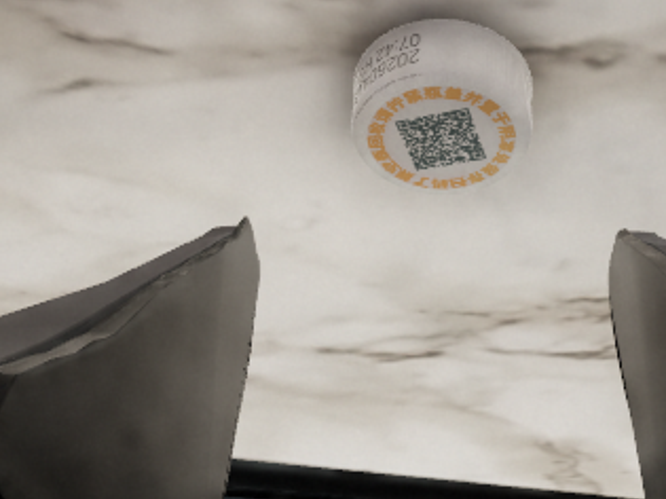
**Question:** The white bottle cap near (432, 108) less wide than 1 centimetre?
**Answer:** No

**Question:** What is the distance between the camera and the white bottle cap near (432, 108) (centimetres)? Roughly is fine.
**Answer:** 14 centimetres

